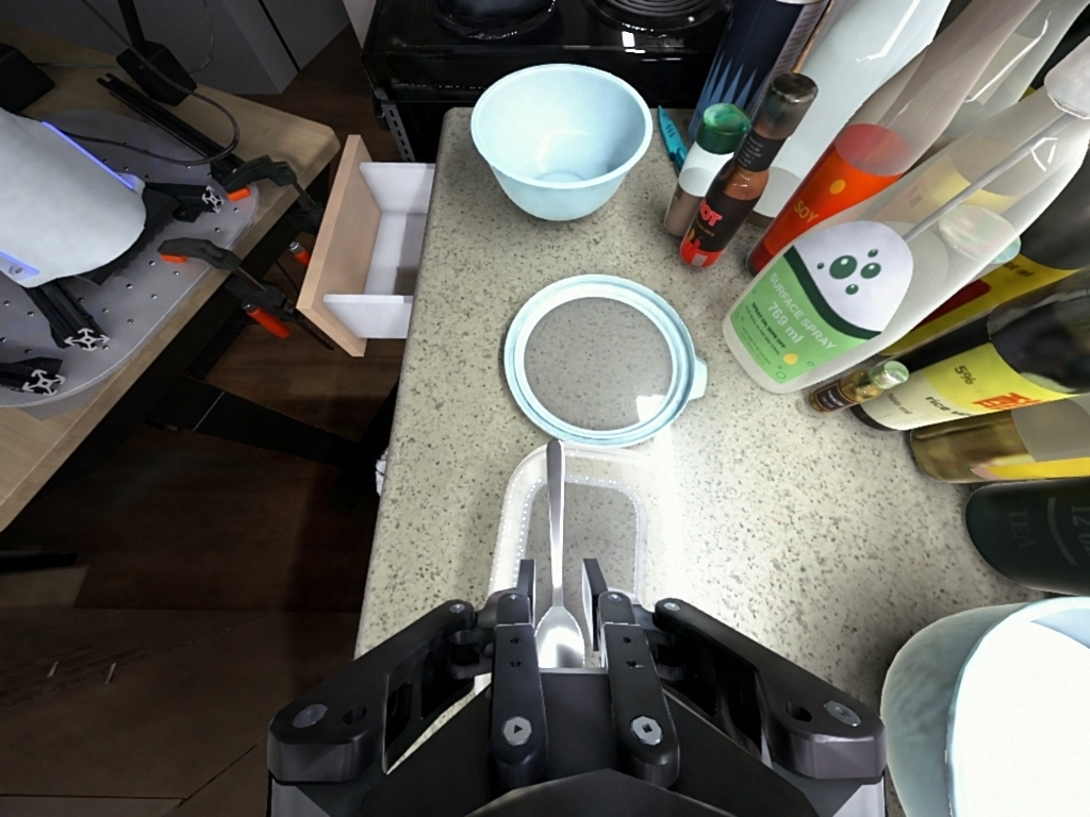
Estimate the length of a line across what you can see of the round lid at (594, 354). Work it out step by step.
Real size: about 19.2 cm
Edge pixels: (548, 285), (650, 437)
Size in pixels = sqrt((650 - 548)^2 + (437 - 285)^2) = 183 px
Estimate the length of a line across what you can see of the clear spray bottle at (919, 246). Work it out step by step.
Real size: about 7.4 cm
Edge pixels: (881, 190), (952, 295)
Size in pixels = sqrt((952 - 881)^2 + (295 - 190)^2) = 127 px
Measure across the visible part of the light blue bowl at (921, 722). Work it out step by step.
Real size: about 13.3 cm
Edge pixels: (895, 786), (1028, 602)
Size in pixels = sqrt((1028 - 895)^2 + (786 - 602)^2) = 227 px
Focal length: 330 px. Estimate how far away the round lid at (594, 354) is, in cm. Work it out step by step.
Depth = focal length * real size / size in pixels = 330 * 19.2 / 183 = 34.6 cm
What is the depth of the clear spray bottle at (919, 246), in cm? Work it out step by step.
Depth = focal length * real size / size in pixels = 330 * 7.4 / 127 = 19.2 cm
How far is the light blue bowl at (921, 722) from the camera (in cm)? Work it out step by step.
Depth = focal length * real size / size in pixels = 330 * 13.3 / 227 = 19.3 cm
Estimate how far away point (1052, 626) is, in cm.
21.9
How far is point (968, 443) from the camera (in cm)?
26.5
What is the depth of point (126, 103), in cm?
52.1
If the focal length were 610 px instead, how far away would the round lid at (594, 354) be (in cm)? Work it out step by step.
Depth = focal length * real size / size in pixels = 610 * 19.2 / 183 = 64.0 cm
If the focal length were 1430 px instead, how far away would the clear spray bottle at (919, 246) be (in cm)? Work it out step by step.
Depth = focal length * real size / size in pixels = 1430 * 7.4 / 127 = 83.3 cm
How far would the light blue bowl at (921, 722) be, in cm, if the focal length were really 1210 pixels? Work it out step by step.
Depth = focal length * real size / size in pixels = 1210 * 13.3 / 227 = 70.9 cm
